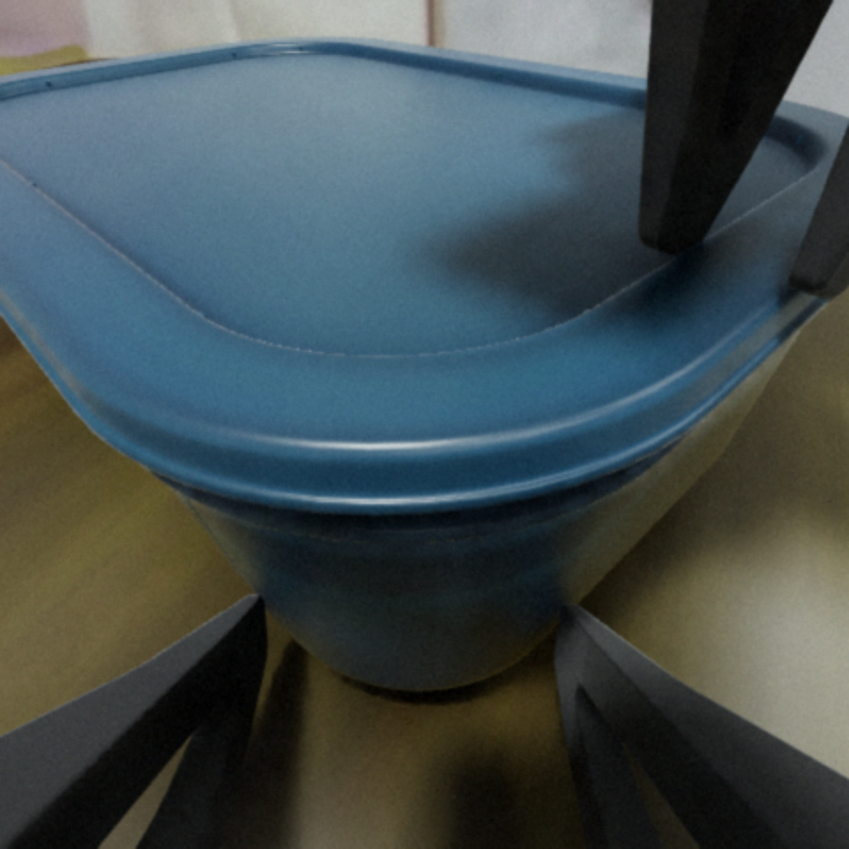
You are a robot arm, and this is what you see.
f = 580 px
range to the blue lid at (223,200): 4.4 inches
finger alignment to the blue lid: left by 1.4 inches / up by 3.0 inches
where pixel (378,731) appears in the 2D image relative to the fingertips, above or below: below
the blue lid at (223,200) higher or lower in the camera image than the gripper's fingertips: higher
